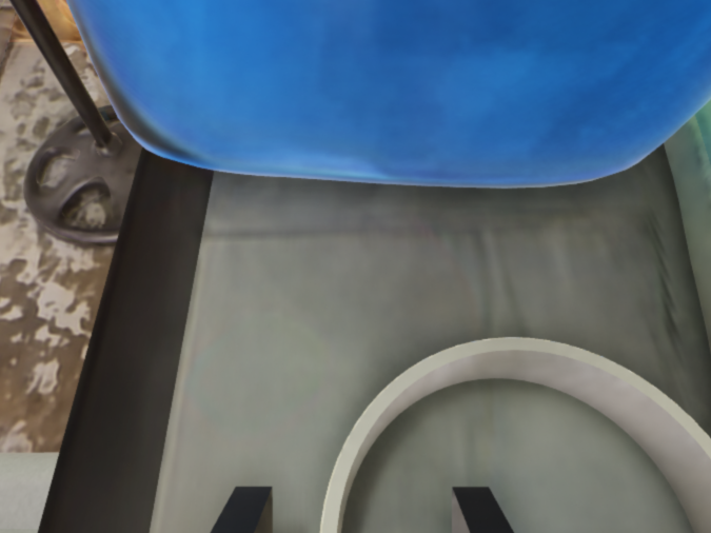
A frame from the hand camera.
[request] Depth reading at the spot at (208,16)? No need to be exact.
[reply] Somewhere near 10 cm.
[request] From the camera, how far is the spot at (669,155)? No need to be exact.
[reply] Looks like 17 cm.
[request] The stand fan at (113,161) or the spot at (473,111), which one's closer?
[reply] The spot at (473,111) sits closer.
